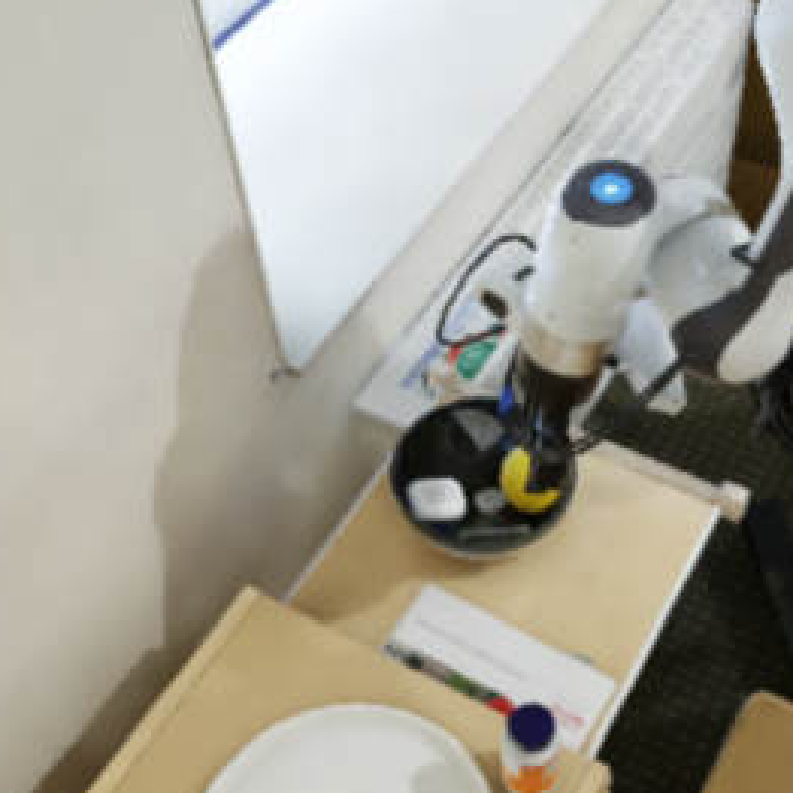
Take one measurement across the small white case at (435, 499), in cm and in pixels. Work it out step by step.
True span ≈ 5.9 cm
Edge pixels: (408, 499), (466, 499)
Span in pixels = 466 - 408 = 58 px
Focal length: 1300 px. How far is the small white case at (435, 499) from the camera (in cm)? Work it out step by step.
Distance from the camera = focal length · true span / span in pixels = 1300 · 5.9 / 58 = 132.2 cm
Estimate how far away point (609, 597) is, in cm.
131.3
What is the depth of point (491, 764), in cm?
116.2
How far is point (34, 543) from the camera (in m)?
1.10
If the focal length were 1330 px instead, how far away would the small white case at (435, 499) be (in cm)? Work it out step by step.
Distance from the camera = focal length · true span / span in pixels = 1330 · 5.9 / 58 = 135.3 cm
